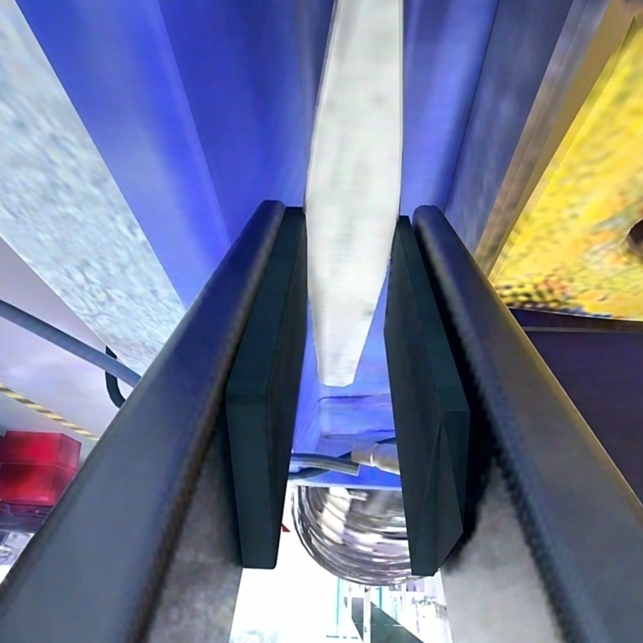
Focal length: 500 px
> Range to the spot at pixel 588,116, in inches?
2.3
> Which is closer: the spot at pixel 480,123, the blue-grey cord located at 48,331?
spot at pixel 480,123
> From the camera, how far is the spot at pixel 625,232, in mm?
78
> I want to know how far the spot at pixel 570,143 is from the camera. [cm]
6.2
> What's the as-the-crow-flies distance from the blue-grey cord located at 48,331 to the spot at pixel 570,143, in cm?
19.6
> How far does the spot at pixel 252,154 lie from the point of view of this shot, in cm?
7.9
